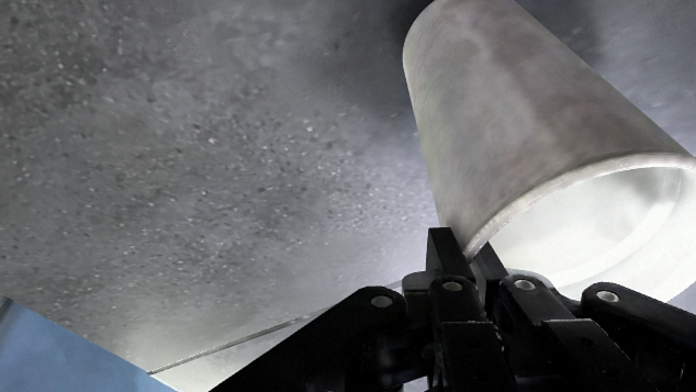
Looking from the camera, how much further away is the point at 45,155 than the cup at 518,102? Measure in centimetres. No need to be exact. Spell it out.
fifteen centimetres

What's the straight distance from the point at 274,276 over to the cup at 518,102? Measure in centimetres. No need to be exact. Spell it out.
thirty centimetres

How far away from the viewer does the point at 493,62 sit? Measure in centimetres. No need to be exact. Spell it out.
eighteen centimetres

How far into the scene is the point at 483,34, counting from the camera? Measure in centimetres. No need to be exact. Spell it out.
twenty centimetres

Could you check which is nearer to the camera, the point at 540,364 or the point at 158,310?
the point at 540,364

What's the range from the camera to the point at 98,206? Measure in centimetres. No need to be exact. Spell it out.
thirty-five centimetres

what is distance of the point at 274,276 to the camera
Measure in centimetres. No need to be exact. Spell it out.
forty-two centimetres

